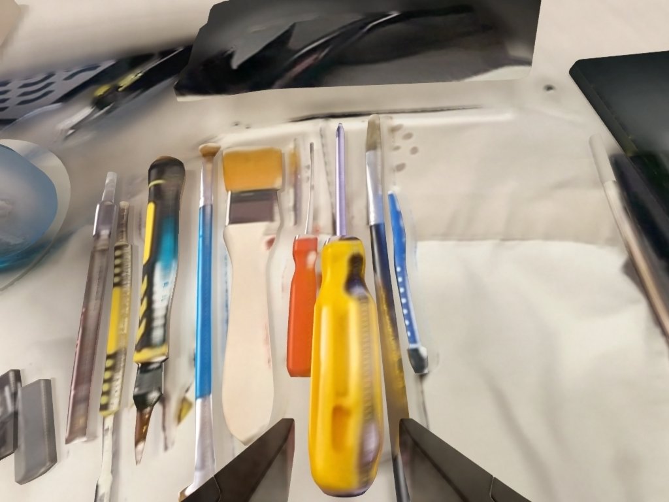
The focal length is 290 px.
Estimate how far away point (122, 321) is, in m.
0.14
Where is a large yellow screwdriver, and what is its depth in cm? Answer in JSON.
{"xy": [360, 425], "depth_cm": 10.2}
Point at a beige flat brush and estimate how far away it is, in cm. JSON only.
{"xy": [242, 416], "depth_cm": 11.9}
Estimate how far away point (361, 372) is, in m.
0.11
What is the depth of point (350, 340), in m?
0.11
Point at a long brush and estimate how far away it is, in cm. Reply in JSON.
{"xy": [397, 395], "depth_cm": 12.2}
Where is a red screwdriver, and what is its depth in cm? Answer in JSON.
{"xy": [298, 333], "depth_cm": 12.7}
